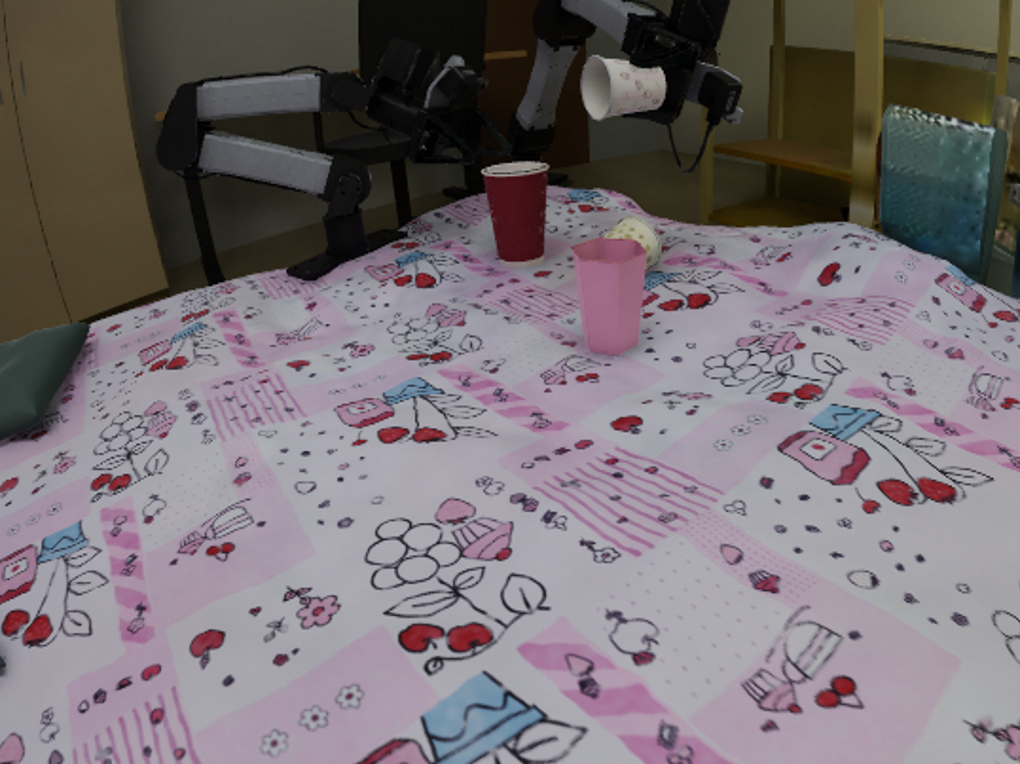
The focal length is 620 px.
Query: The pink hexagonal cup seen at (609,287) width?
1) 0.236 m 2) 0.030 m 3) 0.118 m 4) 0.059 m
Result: 4
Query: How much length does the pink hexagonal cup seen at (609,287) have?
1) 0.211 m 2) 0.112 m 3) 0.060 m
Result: 2
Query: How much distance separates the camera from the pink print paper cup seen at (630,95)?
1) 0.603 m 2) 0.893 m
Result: 1
